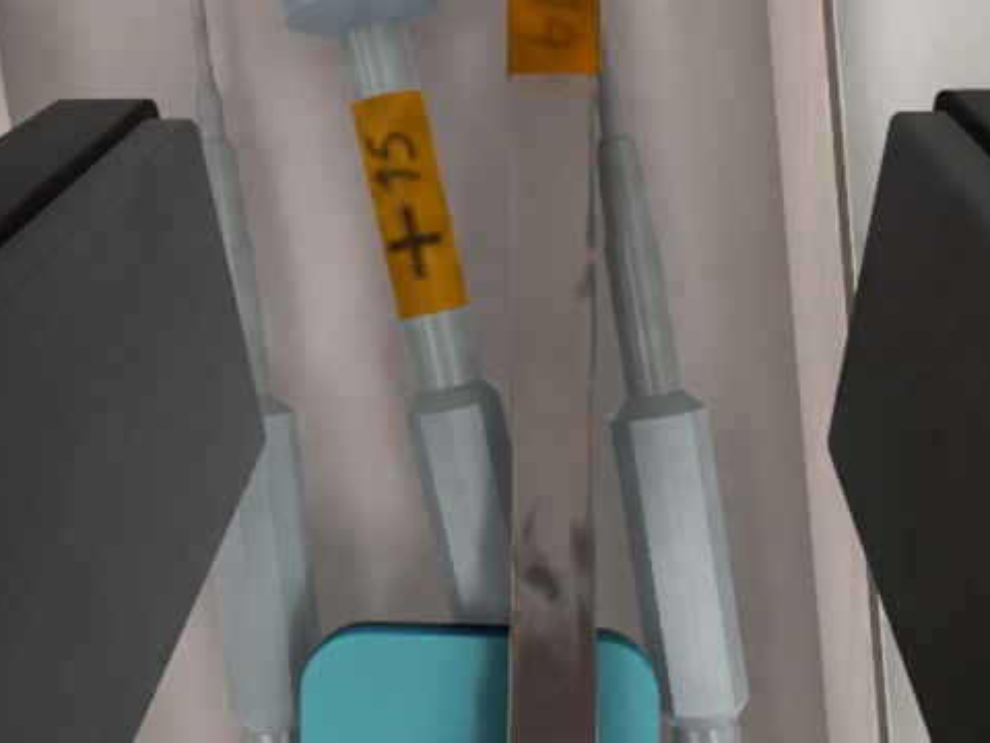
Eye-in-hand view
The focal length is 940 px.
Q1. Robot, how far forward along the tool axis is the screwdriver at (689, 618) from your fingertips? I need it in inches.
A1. roughly 0.5 in

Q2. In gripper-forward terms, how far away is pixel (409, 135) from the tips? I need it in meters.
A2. roughly 0.038 m

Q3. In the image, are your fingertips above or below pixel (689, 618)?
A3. above

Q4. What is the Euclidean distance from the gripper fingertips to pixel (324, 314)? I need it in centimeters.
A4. roughly 5.5 cm

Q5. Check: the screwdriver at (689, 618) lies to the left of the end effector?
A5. nope

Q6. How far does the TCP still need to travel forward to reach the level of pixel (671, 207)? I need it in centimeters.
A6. roughly 4.6 cm

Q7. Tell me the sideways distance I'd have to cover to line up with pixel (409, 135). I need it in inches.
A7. left 0.6 in

